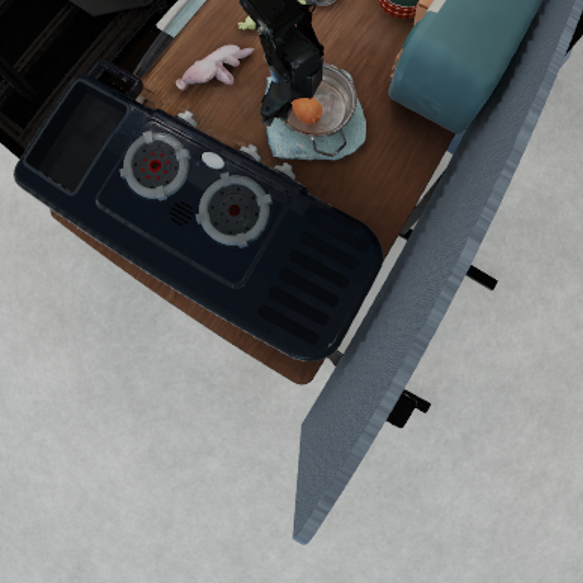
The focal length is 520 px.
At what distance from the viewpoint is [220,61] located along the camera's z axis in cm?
63.1

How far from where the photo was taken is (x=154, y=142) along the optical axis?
58.9 centimetres

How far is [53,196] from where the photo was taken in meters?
0.595

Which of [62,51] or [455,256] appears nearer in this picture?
[455,256]

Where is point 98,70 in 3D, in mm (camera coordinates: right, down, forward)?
(-262, -283, 620)

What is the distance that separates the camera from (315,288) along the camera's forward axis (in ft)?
1.885

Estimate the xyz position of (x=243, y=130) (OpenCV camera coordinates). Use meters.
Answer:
(-0.063, -0.202, 0.638)

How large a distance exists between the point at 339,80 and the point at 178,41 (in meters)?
0.236

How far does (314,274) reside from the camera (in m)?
0.577

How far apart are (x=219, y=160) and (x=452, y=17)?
30.8cm

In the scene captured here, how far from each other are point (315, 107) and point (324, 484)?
44.0cm

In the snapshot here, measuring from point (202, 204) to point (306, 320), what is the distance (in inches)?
6.80

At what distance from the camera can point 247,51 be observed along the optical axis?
63.6 centimetres

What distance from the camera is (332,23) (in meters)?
0.647

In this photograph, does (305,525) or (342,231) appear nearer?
(305,525)

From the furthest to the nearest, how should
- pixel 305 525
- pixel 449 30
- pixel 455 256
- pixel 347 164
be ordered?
1. pixel 347 164
2. pixel 449 30
3. pixel 455 256
4. pixel 305 525

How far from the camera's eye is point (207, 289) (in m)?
0.580
